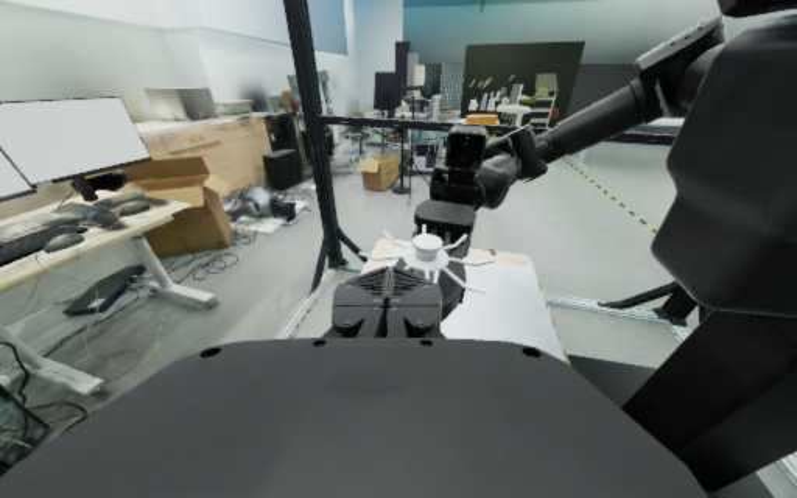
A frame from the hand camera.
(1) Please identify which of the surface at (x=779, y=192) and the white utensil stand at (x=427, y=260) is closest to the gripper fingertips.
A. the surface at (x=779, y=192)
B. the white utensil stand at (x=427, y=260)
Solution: B
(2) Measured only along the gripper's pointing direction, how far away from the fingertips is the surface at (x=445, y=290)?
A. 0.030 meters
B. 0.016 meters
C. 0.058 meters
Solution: C
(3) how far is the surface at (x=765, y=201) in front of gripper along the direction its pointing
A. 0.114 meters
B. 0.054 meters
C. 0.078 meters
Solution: A
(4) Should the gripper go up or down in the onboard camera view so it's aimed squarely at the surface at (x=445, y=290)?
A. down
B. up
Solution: A
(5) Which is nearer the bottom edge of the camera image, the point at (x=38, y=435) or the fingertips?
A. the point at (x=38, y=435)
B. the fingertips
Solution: A
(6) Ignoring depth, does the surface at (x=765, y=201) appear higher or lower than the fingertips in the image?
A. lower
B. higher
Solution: B
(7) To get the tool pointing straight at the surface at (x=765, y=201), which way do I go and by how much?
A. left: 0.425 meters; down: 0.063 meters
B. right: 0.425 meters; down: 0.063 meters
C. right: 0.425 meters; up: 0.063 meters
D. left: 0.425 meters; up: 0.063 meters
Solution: C
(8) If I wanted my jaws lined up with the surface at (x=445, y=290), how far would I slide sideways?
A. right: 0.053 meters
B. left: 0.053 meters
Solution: A
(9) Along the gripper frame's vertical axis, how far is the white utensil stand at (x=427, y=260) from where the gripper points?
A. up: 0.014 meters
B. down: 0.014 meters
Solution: A
